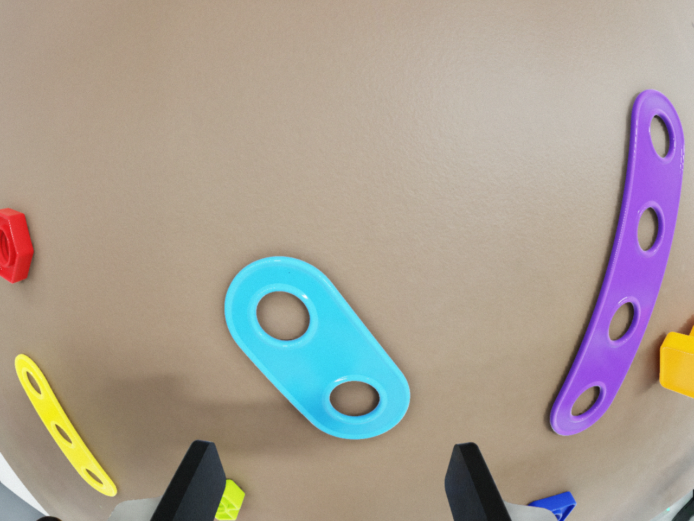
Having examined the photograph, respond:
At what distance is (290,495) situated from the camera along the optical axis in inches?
6.55

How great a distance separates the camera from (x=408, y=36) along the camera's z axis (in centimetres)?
10.5

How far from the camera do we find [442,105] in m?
0.112

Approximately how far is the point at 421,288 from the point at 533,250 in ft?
0.176

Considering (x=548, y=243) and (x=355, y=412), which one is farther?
(x=355, y=412)

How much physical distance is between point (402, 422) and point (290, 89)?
0.161 metres

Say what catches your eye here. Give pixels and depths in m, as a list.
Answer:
- blue plate [329,360]: 0.134 m
- long purple plate [641,288]: 0.122 m
- yellow plate [48,404]: 0.160 m

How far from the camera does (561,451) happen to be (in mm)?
154

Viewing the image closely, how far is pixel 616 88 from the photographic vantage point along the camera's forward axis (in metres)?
0.103

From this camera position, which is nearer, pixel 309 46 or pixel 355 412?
pixel 309 46

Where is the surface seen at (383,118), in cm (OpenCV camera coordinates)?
(1.4, -5.4, 11.4)

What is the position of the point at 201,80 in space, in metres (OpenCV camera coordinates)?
(-0.062, -0.076, 0.112)

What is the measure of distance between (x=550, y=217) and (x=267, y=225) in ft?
0.397

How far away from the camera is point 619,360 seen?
13.2 centimetres

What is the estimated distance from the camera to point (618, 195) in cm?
11.6

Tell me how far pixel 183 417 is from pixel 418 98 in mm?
200

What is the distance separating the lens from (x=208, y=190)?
0.123 m
